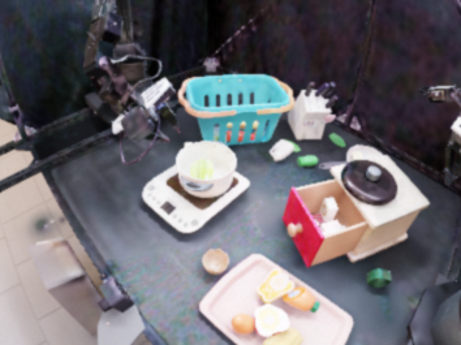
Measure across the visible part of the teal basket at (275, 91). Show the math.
Real span ≈ 24.7 cm
Edges: (187, 112), (294, 106)
Span in pixels = sqrt((294 - 187)^2 + (112 - 106)^2) = 107 px
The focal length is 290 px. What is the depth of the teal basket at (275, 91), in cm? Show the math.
Depth = focal length * real span / span in pixels = 290 * 24.7 / 107 = 66.9 cm
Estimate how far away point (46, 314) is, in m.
1.052
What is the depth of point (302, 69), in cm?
84.7
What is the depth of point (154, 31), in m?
0.931
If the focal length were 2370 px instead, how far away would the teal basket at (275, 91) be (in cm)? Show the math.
Depth = focal length * real span / span in pixels = 2370 * 24.7 / 107 = 547.1 cm
